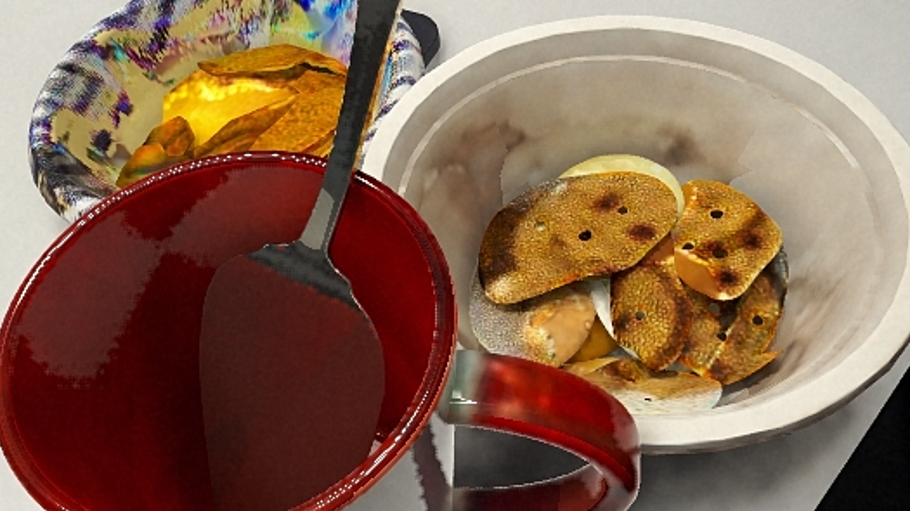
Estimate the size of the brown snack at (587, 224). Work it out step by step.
Actual size ≈ 6.7 cm
Edges: (478, 257), (675, 198)
Size in pixels = √((675 - 478)² + (257 - 198)²) = 206 px
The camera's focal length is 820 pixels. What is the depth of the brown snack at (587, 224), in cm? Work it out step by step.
Distance = focal length · actual size / size in pixels = 820 · 6.7 / 206 = 26.7 cm
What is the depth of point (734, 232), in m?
0.259
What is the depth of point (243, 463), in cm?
20.2
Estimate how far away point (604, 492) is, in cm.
18.1
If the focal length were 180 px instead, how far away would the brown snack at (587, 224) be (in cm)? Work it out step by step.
Distance = focal length · actual size / size in pixels = 180 · 6.7 / 206 = 5.9 cm
